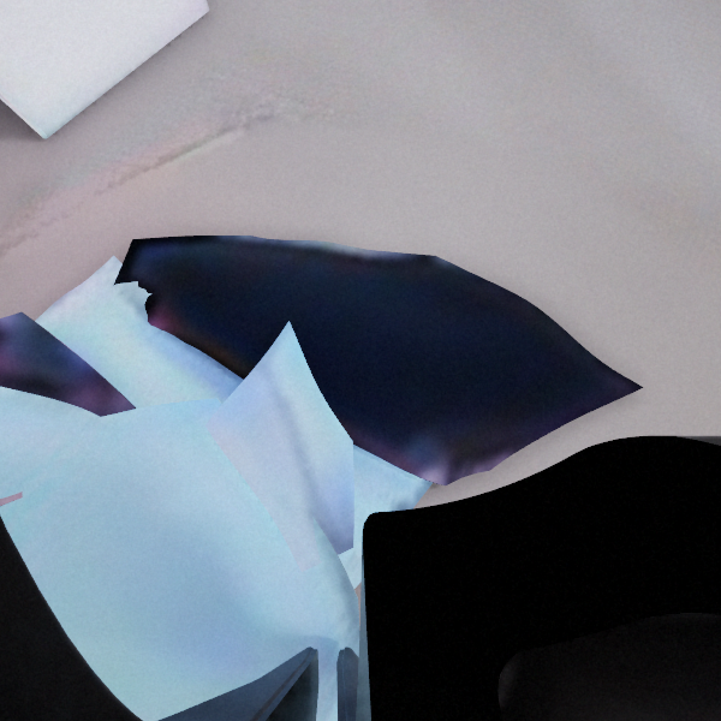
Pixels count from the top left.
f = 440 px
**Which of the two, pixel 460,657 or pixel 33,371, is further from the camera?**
Farther: pixel 33,371

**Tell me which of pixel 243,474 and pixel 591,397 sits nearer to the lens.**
It's pixel 243,474.

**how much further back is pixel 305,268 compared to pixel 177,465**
Around 6.3 cm deeper.

